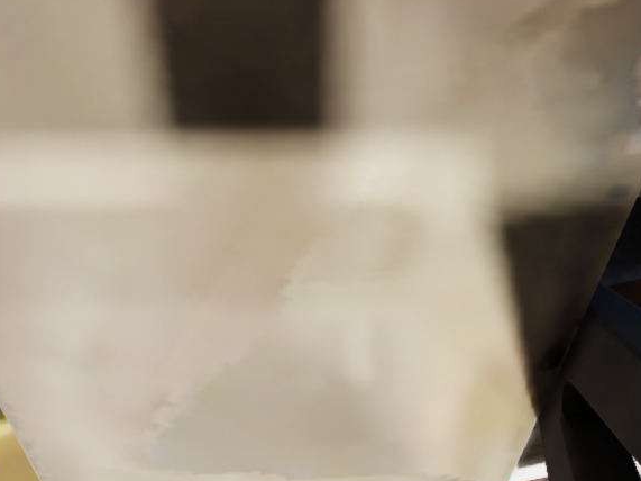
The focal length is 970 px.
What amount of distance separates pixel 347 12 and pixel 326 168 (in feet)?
0.053

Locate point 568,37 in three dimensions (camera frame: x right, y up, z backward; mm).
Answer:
(17, 14, -67)

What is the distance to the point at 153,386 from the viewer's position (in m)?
0.108

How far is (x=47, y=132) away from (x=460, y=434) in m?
0.068

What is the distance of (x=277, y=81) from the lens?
0.069m

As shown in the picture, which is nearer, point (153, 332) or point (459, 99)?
point (459, 99)

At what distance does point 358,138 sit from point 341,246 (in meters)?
0.015

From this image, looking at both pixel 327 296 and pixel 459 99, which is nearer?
pixel 459 99

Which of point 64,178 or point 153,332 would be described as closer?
point 64,178

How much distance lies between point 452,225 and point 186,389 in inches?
1.58

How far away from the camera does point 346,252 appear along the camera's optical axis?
8.7 cm

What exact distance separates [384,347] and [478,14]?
45 millimetres

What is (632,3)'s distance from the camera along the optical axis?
0.064 metres

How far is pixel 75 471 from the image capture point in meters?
0.127

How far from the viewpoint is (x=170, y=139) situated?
0.244 ft

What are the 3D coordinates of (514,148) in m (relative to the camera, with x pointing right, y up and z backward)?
(0.015, 0.007, -0.076)

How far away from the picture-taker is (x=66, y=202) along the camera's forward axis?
8.0 cm

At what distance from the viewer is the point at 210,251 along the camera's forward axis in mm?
87

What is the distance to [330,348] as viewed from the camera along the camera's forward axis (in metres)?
0.102

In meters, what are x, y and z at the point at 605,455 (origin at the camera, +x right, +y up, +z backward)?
(0.030, -0.023, -0.105)
